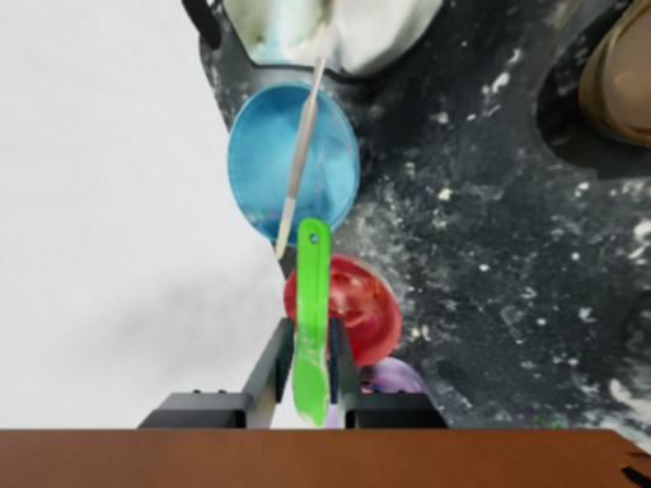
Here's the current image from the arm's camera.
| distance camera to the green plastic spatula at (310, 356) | 13.5 centimeters |
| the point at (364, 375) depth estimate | 19.1 centimeters |
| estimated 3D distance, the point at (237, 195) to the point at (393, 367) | 20.9 centimeters |
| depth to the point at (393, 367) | 19.8 centimeters |
